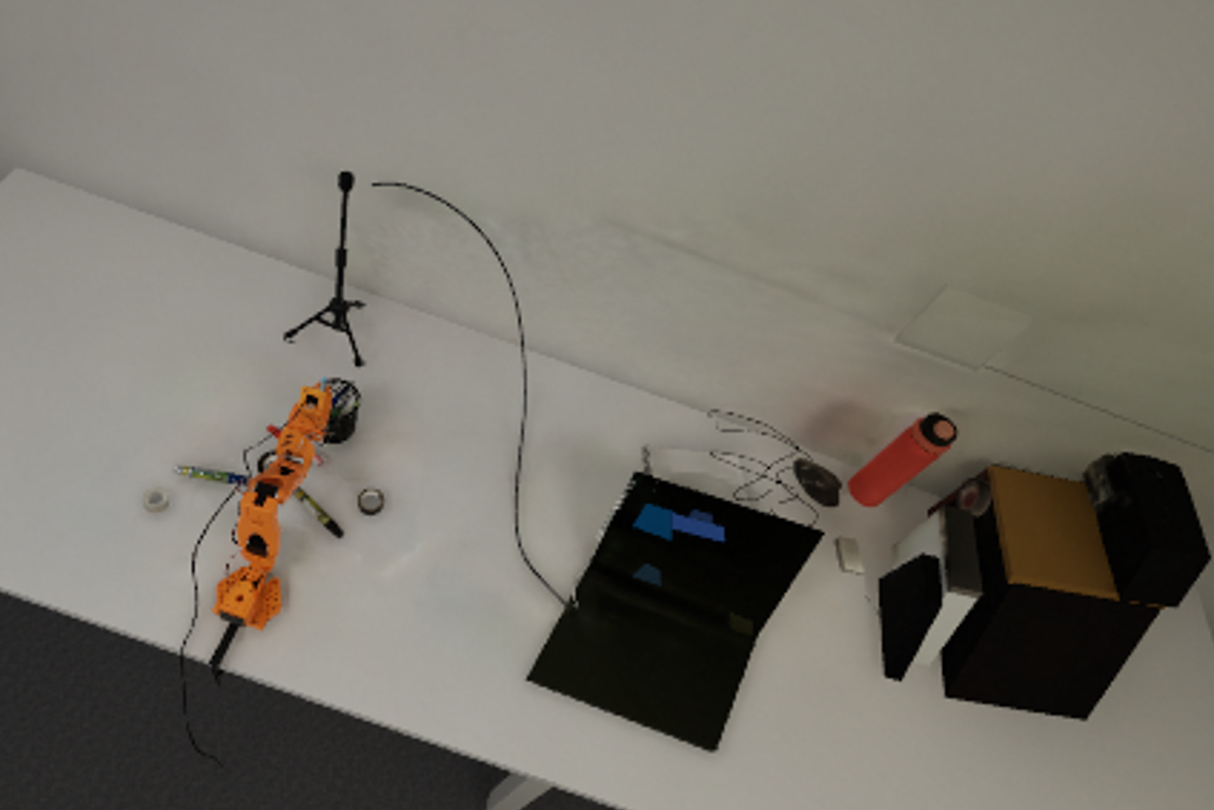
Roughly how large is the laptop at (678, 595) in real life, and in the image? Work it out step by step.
Real span ≈ 40.3 cm
Edges: (620, 714), (726, 501)
Span in pixels = √((726 - 620)² + (714 - 501)²) = 238 px
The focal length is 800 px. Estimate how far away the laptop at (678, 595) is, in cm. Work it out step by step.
Distance from the camera = focal length × real span / span in pixels = 800 × 40.3 / 238 = 135.5 cm
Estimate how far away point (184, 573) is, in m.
1.346
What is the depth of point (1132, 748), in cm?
153.5
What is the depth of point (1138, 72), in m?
1.051
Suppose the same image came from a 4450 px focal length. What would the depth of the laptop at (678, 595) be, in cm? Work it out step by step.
Distance from the camera = focal length × real span / span in pixels = 4450 × 40.3 / 238 = 753.5 cm
